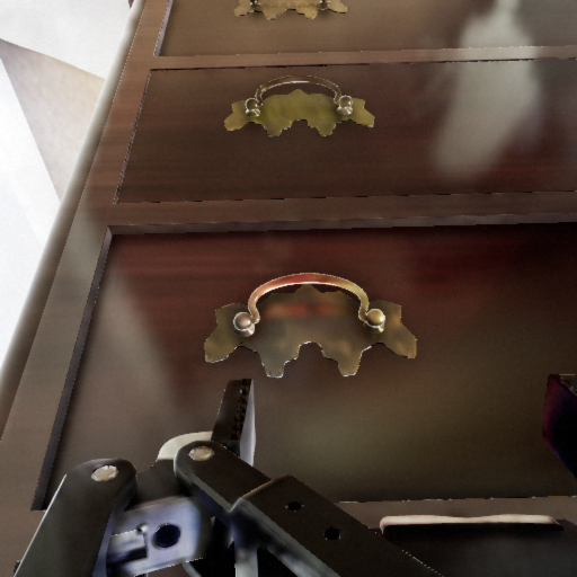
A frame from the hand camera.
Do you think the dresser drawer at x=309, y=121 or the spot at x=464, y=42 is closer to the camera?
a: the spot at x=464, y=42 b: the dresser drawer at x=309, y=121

b: the dresser drawer at x=309, y=121

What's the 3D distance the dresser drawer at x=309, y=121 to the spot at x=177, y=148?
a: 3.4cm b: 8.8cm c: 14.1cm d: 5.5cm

b: 8.8cm

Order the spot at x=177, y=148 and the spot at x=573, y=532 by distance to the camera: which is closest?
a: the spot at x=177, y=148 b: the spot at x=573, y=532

b: the spot at x=573, y=532

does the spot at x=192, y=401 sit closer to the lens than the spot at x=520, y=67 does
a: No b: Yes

b: Yes

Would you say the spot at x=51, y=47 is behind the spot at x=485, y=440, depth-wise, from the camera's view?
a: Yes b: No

a: Yes

